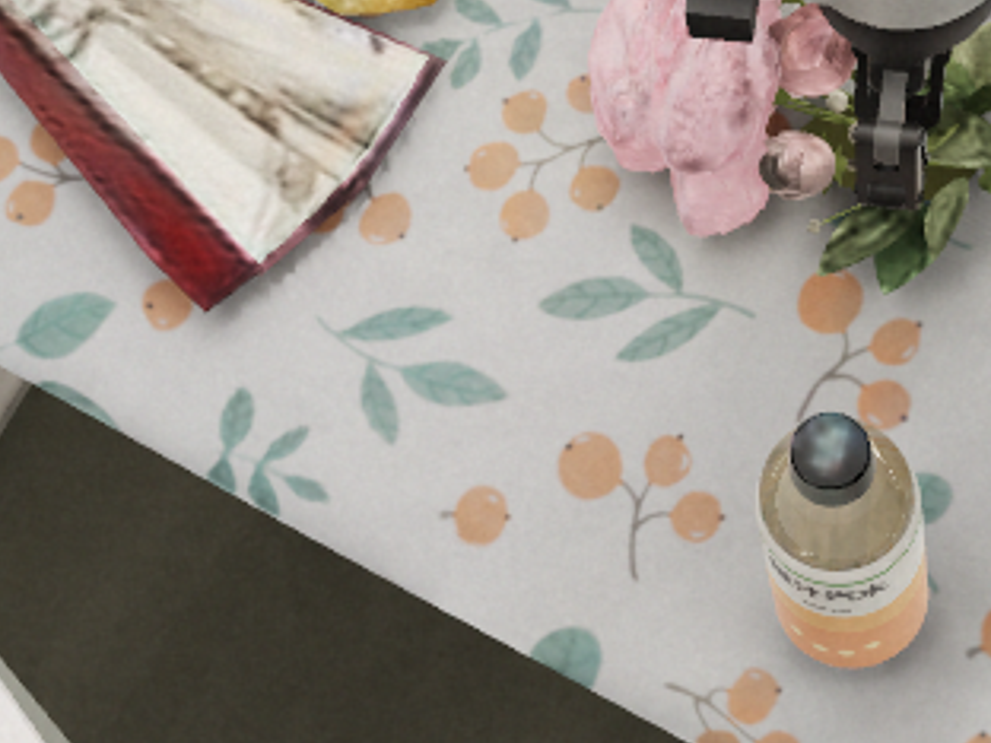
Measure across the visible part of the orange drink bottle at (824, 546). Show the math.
Real size: about 6.2 cm
Edges: (766, 552), (924, 536)
Size in the image = sqrt((924 - 766)^2 + (552 - 536)^2) = 159 px
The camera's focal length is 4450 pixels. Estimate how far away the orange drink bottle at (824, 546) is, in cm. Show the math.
Distance = focal length * real size / size in the image = 4450 * 6.2 / 159 = 173.5 cm
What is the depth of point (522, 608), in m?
1.861
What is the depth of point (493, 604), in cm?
186.3
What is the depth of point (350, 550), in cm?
187.9
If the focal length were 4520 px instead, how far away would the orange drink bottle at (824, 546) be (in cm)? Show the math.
Distance = focal length * real size / size in the image = 4520 * 6.2 / 159 = 176.3 cm
